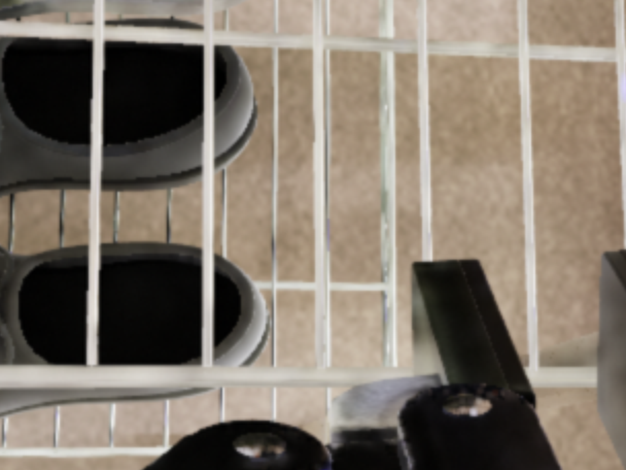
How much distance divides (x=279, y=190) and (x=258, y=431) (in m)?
0.879

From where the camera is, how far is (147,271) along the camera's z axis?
31.23 inches

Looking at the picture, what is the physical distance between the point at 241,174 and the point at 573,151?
0.238m

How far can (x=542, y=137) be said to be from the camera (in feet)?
3.426

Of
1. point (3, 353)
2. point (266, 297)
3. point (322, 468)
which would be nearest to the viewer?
point (322, 468)

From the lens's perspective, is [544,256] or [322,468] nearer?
[322,468]

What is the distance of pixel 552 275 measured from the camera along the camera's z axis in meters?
1.026

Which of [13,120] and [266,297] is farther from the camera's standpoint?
[266,297]

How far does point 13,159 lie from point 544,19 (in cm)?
45.5

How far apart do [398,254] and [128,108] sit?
0.880 ft

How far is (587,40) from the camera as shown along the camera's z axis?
3.492 ft

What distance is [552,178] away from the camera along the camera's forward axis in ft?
3.411

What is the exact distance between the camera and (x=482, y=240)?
1.022 metres

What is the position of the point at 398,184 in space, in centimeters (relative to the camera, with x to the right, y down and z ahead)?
(5.9, -3.5, 101.9)

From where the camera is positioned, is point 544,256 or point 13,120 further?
point 544,256

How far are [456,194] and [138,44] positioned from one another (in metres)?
0.303

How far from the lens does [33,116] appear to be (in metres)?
0.802

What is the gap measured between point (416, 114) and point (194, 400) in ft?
0.829

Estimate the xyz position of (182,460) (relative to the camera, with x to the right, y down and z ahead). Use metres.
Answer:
(-0.011, 0.019, 0.121)

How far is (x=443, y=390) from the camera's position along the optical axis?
132mm

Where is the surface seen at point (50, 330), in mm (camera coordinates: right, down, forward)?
(-139, 51, 782)

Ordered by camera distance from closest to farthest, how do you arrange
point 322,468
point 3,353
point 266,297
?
point 322,468 → point 3,353 → point 266,297

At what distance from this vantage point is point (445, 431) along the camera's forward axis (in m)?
0.125
